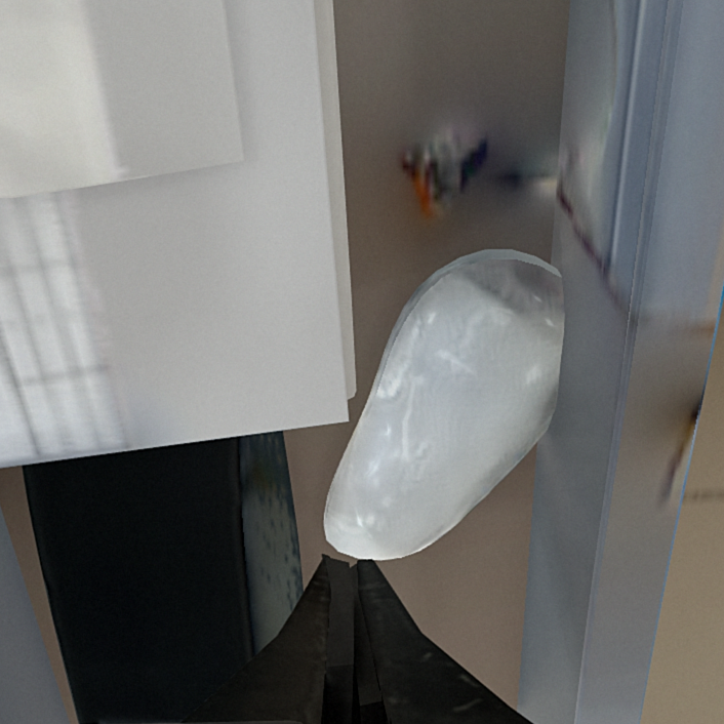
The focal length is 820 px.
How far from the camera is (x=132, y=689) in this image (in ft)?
0.499

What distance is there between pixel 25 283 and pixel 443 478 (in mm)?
78

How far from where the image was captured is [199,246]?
94 mm

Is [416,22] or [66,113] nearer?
[66,113]

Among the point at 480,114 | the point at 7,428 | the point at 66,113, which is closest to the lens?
the point at 66,113

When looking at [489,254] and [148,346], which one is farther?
[489,254]

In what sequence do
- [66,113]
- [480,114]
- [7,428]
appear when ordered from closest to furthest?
1. [66,113]
2. [7,428]
3. [480,114]

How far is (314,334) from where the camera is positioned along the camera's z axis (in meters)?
0.100

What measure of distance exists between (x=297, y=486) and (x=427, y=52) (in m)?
0.081

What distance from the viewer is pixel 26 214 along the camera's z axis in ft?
0.297

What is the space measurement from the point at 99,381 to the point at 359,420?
5.7 centimetres

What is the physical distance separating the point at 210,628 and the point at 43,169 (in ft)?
0.299

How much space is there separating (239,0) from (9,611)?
0.418 feet

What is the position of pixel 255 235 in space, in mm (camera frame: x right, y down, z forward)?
(-12, -14, 94)

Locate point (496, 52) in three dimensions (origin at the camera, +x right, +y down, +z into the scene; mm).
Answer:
(20, -45, 121)

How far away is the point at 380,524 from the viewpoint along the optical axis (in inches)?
5.81

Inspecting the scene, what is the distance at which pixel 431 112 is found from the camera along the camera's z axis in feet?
0.408

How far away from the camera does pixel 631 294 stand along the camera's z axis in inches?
3.89

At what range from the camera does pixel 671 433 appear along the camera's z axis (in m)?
0.106

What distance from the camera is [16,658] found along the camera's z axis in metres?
0.161

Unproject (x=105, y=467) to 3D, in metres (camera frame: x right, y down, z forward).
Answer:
(-0.041, 0.017, 0.133)
